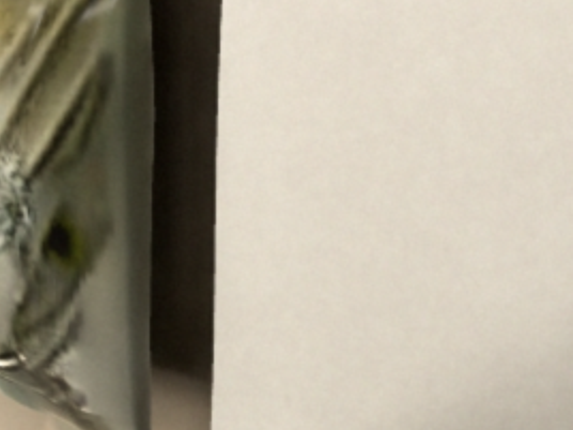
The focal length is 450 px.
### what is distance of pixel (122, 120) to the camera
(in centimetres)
6.5

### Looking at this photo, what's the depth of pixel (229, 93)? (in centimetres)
6.6

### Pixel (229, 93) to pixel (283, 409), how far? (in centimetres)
6.1

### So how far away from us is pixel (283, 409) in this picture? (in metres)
0.085

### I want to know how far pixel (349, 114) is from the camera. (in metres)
0.063

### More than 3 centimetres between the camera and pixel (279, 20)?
Yes.

